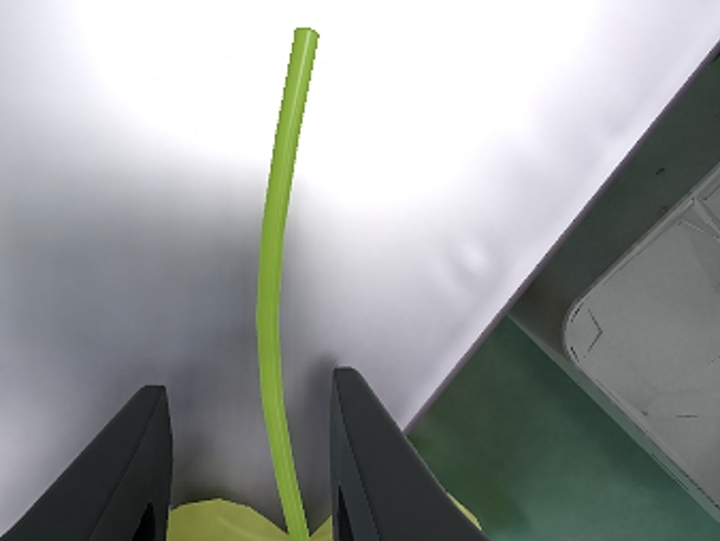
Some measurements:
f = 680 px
Which object, the spot at <701, 348> or the spot at <586, 143>, has more distance to the camera? Answer: The spot at <701, 348>
Estimate the camera's range to the spot at <203, 294>. Use m. Answer: Roughly 0.099 meters
What distance is the spot at <471, 226> from the camera at? Use m. Answer: Roughly 0.102 meters
Tell me the distance between the camera and the spot at <26, 312>. Use m. Answer: Roughly 0.095 meters
Looking at this photo, what's the depth of the spot at <18, 145>? Use m. Answer: Roughly 0.091 meters
From the camera, how far is the spot at <248, 33>? Use m. Answer: Roughly 0.092 meters
